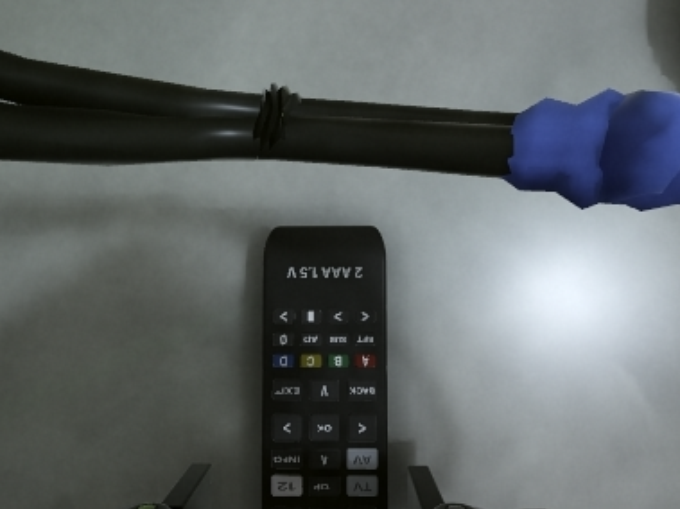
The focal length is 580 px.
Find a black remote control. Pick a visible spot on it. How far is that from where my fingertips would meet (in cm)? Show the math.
Where the fingertips would meet: pixel (309, 494), depth: about 19.4 cm
Black remote control: pixel (318, 362), depth: about 18.9 cm
Forward = object depth - fingertip depth = 18.9 - 19.4 = -0.5 cm
Right of the fingertips: about 0.3 cm
Down from the fingertips: about -4.5 cm
Straight-line distance = sqrt(forward^2 + right^2 + down^2) = sqrt((-0.5)^2 + 0.3^2 + (-4.5)^2) = 4.5 cm
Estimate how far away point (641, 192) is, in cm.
6.0
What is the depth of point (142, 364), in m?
0.214
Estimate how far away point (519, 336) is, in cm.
21.2
